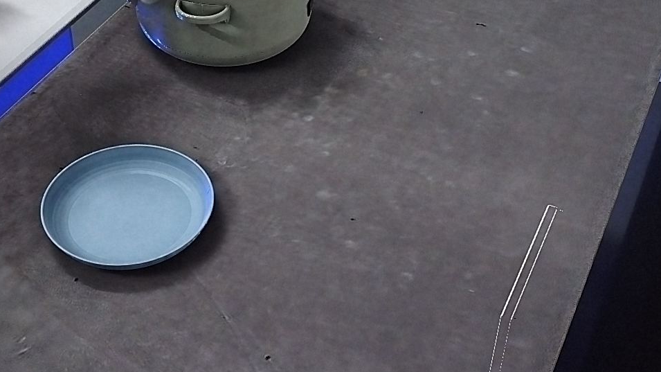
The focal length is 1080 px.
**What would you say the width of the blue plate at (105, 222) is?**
20 centimetres

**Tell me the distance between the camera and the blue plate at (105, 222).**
127 centimetres

